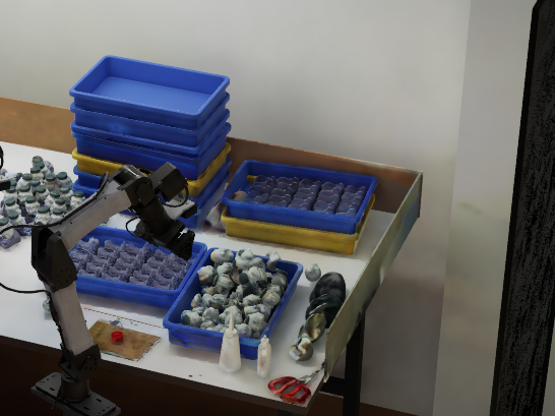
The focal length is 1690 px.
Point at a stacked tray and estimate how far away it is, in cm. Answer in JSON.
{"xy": [180, 87], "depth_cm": 464.6}
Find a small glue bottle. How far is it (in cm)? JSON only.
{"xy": [265, 351], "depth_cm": 396.0}
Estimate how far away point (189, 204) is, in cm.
384.5
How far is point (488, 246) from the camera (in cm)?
456.4
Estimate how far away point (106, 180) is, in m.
3.691
